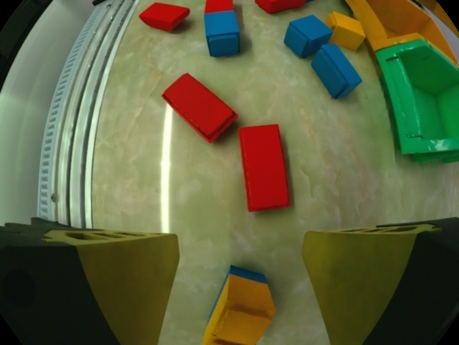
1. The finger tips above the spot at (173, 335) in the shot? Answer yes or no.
Yes
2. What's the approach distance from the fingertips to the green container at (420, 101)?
8.3 cm
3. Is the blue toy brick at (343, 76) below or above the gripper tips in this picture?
Above
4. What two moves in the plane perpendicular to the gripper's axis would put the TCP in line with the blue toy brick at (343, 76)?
9.6 cm right, 11.4 cm up
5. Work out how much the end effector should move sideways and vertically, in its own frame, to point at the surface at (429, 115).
28.7 cm right, 11.1 cm up
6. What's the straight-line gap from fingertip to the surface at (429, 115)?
31.8 cm
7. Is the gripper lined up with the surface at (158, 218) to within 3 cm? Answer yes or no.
No
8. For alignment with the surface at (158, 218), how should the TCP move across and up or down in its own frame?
6.9 cm left, 1.4 cm down
